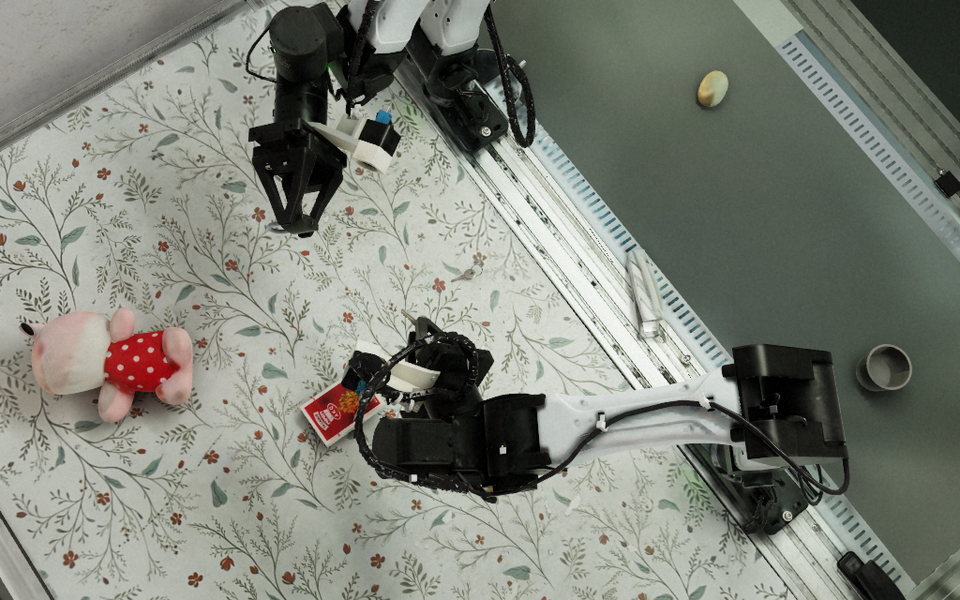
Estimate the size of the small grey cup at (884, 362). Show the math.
True size ≈ 5.8 cm
Endpoints: (884, 344), (884, 390)
Size in the image = 390 - 344 = 46 px
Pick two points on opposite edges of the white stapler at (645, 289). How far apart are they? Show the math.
True size ≈ 11.4 cm
Endpoints: (638, 250), (654, 337)
Size in the image = √((654 - 638)² + (337 - 250)²) = 88 px
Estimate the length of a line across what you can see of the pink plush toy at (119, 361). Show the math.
True size ≈ 17.7 cm
Endpoints: (35, 379), (191, 346)
Size in the image = √((191 - 35)² + (379 - 346)²) = 159 px
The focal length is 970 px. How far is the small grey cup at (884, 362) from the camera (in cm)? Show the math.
Depth = focal length × true size / size in the image = 970 × 5.8 / 46 = 122.3 cm
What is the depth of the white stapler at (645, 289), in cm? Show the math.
Depth = focal length × true size / size in the image = 970 × 11.4 / 88 = 125.7 cm
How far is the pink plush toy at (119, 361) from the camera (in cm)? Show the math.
Depth = focal length × true size / size in the image = 970 × 17.7 / 159 = 108.0 cm
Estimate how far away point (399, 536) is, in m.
1.161
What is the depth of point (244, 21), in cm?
132.4
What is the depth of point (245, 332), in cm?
121.3
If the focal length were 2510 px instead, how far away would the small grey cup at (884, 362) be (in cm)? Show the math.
Depth = focal length × true size / size in the image = 2510 × 5.8 / 46 = 316.5 cm
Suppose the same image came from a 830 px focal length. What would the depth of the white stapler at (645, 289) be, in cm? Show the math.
Depth = focal length × true size / size in the image = 830 × 11.4 / 88 = 107.5 cm
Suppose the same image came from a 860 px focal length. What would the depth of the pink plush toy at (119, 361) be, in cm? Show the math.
Depth = focal length × true size / size in the image = 860 × 17.7 / 159 = 95.7 cm
